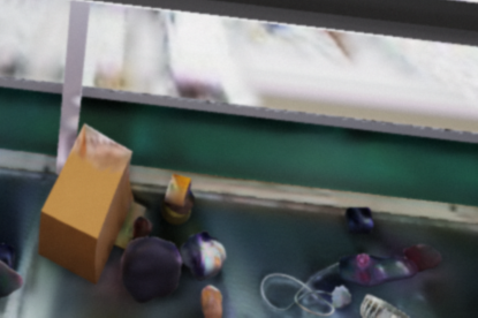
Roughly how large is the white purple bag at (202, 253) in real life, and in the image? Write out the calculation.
Real size ≈ 10.9 cm
Edges: (189, 237), (218, 273)
Apparent size = sqrt((218 - 189)^2 + (273 - 237)^2) = 46 px
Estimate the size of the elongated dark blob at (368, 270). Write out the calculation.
Real size ≈ 18.8 cm
Edges: (339, 270), (417, 270)
Apparent size = 417 - 339 = 78 px
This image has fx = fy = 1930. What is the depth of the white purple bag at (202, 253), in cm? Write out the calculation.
Distance from the camera = focal length * real size / apparent size = 1930 * 10.9 / 46 = 457.3 cm
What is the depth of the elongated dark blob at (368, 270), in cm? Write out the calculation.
Distance from the camera = focal length * real size / apparent size = 1930 * 18.8 / 78 = 465.2 cm
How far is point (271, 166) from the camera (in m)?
4.767
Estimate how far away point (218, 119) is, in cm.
481.8
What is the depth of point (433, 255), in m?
4.668
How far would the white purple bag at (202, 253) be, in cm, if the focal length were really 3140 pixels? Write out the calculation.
Distance from the camera = focal length * real size / apparent size = 3140 * 10.9 / 46 = 744.0 cm
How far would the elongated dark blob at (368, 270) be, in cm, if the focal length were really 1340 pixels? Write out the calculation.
Distance from the camera = focal length * real size / apparent size = 1340 * 18.8 / 78 = 323.0 cm
